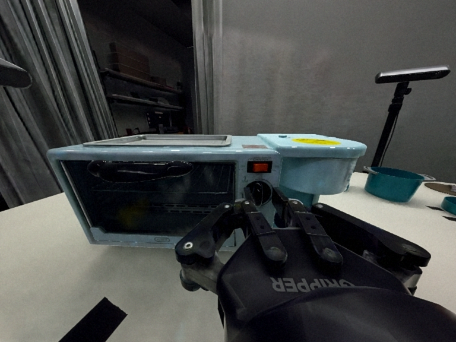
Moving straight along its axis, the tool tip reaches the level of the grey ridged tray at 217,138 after 0.173 metres.
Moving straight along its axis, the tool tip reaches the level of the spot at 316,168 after 0.021 metres.
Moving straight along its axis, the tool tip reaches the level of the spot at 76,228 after 0.101 metres.
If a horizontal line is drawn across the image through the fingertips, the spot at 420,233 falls below it.
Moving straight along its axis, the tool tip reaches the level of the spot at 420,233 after 0.113 metres.
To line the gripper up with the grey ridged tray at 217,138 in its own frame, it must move 0.062 metres up.
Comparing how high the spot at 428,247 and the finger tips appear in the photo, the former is lower.
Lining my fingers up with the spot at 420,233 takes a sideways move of 0.391 metres right.
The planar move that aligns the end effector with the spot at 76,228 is 0.403 metres left and 0.144 metres down.
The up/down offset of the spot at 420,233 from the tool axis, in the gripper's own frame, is 0.143 metres down.
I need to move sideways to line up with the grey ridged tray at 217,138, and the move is 0.071 metres left.
